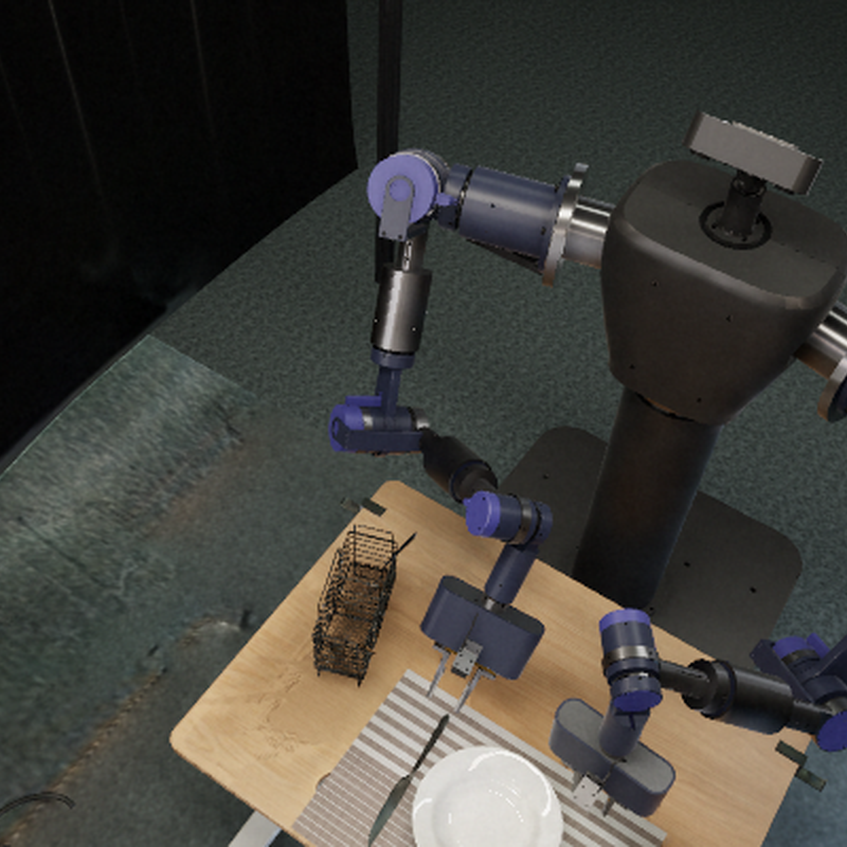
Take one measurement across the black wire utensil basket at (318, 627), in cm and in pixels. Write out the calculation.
True span ~ 10.6 cm
Opposite edges: (322, 594), (385, 613)
Span in the image = sqrt((385 - 322)**2 + (613 - 594)**2) = 66 px
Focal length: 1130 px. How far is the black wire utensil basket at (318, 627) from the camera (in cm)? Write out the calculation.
Distance = focal length * true span / span in the image = 1130 * 10.6 / 66 = 181.5 cm
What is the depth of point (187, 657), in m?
2.449
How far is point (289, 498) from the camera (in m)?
2.717
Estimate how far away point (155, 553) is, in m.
2.610
